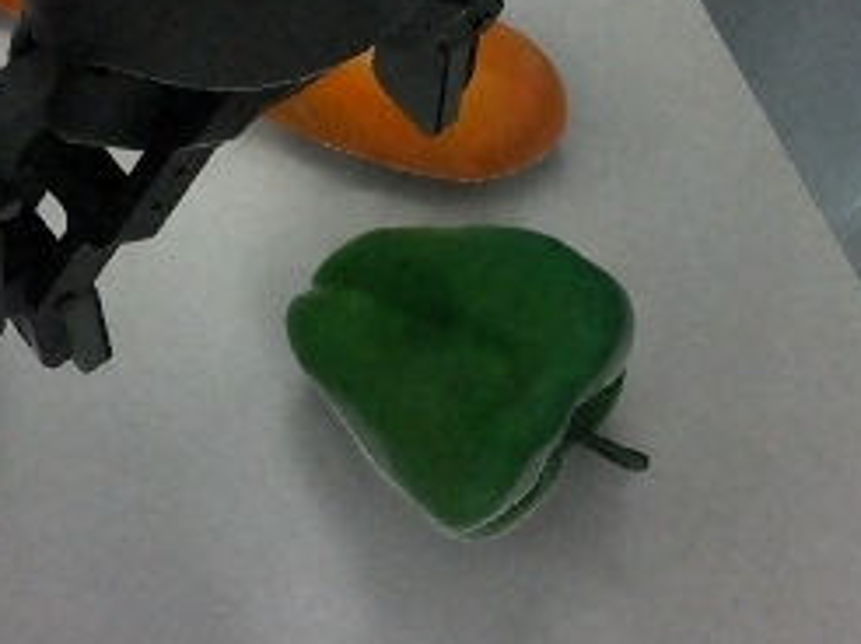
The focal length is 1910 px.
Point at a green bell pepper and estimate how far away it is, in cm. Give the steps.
Position in the image: (505, 355)
Edges: (343, 424), (629, 294)
Span in the image = sqrt((629 - 343)^2 + (424 - 294)^2) = 314 px
Real span ≈ 8.1 cm
Distance from the camera = focal length * real span / span in the image = 1910 * 8.1 / 314 = 49.3 cm
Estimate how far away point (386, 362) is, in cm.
48.6
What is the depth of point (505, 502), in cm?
47.2
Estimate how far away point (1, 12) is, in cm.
60.5
